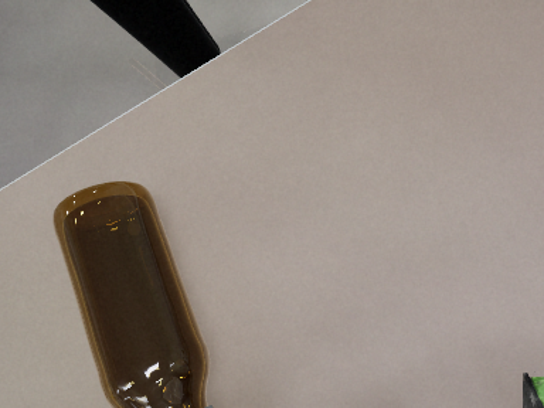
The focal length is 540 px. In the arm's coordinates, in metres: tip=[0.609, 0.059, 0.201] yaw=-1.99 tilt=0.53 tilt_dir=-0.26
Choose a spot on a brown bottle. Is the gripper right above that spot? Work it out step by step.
Brown bottle: pixel (162, 363)
Where the gripper would land: (401, 363)
Error right in the image ≈ -0.108 m
Error up in the image ≈ 0.014 m
Image right, in the arm's axes = (cos(yaw), sin(yaw)) = (cos(-1.99), sin(-1.99)) = (-0.407, -0.913)
Image up, in the arm's axes = (-sin(yaw), cos(yaw)) = (0.913, -0.407)
Move = error right · image right + error up · image up = -0.108 · (-0.407, -0.913) + 0.014 · (0.913, -0.407) = (0.057, 0.093) m
Goal = tip + move = (0.609, 0.059) + (0.057, 0.093) = (0.666, 0.152) m
Distance to move = √(0.057² + 0.093²) = 0.109 m
Lined up (within 0.02 m)? 0.109 ≥ 0.02, so no
